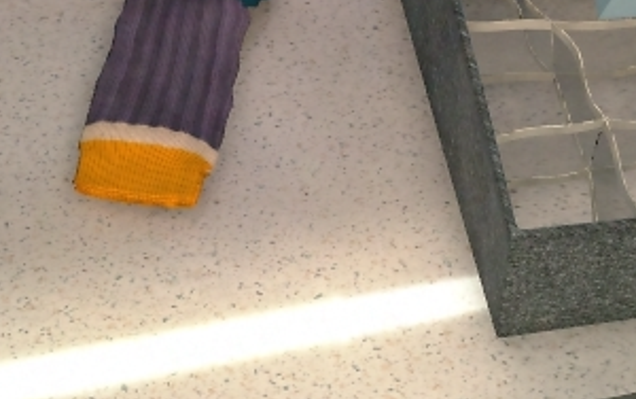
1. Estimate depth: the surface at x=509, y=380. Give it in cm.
Somewhere near 91.6 cm.
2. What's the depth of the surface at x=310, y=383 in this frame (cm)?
About 90.9 cm from the camera.
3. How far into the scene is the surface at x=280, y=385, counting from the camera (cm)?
Roughly 90.7 cm.
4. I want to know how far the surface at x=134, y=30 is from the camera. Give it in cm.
Approximately 103.5 cm.
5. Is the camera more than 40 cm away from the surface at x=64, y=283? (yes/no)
Yes.
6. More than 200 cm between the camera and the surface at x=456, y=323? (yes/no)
No.
